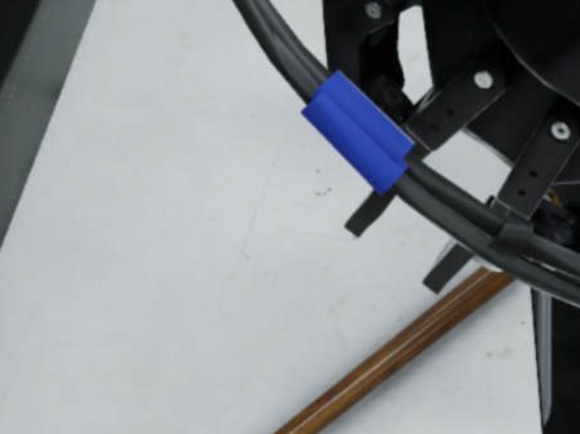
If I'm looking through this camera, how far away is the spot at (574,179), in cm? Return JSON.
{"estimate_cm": 28.8}
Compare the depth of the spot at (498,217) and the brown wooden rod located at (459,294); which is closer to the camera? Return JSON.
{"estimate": "spot at (498,217)"}
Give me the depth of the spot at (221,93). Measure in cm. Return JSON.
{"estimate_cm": 56.5}
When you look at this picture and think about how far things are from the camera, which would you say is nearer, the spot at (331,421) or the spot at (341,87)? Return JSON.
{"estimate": "spot at (341,87)"}
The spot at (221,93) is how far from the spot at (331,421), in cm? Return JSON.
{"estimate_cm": 21.5}
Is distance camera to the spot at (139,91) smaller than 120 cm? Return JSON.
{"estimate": true}
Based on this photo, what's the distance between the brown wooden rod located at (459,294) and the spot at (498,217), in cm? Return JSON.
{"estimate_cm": 28.0}
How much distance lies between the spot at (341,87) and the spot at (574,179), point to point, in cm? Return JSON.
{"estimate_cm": 12.2}
